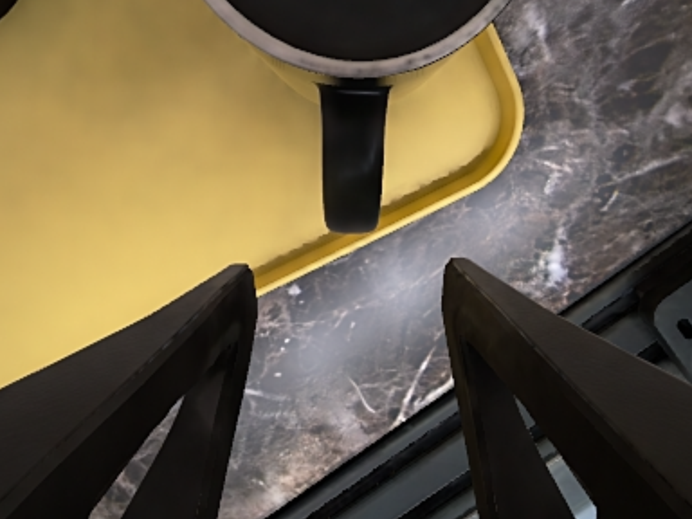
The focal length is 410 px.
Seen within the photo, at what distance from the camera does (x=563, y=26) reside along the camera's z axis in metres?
0.162

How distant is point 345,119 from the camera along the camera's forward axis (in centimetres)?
9.5

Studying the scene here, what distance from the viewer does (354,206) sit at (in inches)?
4.17

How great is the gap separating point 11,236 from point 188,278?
0.084m

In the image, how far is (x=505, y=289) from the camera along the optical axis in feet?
0.245

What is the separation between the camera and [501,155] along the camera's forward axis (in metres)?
0.165

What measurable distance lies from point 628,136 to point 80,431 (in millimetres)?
218

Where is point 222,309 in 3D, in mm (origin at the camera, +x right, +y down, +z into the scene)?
(-22, 6, 78)

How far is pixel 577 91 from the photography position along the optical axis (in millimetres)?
170

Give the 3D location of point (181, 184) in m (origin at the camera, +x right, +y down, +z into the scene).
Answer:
(-0.075, -0.040, 0.185)

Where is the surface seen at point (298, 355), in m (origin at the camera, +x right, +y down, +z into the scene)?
(-0.023, 0.040, 0.214)

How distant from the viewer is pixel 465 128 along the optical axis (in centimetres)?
17.4

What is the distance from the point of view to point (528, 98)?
17.2 centimetres

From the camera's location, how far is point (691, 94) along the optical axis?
17.0 centimetres
